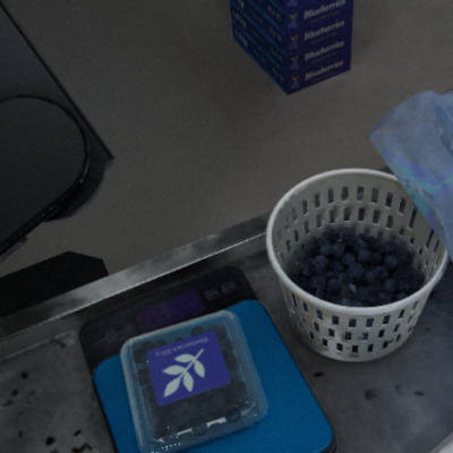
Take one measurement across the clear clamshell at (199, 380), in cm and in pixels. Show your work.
Real size ≈ 11.8 cm
Edges: (129, 402), (254, 364)
Size in pixels = √((254 - 129)² + (402 - 364)²) = 131 px
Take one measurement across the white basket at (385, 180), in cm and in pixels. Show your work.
Real size ≈ 19.3 cm
Edges: (300, 183), (404, 340)
Size in pixels = √((404 - 300)² + (340 - 183)²) = 188 px
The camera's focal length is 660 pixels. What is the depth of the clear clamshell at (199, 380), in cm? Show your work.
Distance from the camera = focal length × real size / size in pixels = 660 × 11.8 / 131 = 59.5 cm
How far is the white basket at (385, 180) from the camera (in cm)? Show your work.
Distance from the camera = focal length × real size / size in pixels = 660 × 19.3 / 188 = 67.8 cm
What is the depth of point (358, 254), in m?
0.740
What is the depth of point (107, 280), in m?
0.721
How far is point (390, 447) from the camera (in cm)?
63.1
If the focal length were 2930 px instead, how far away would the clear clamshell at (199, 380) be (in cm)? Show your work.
Distance from the camera = focal length × real size / size in pixels = 2930 × 11.8 / 131 = 263.9 cm
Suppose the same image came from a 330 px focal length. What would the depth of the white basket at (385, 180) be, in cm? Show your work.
Distance from the camera = focal length × real size / size in pixels = 330 × 19.3 / 188 = 33.9 cm
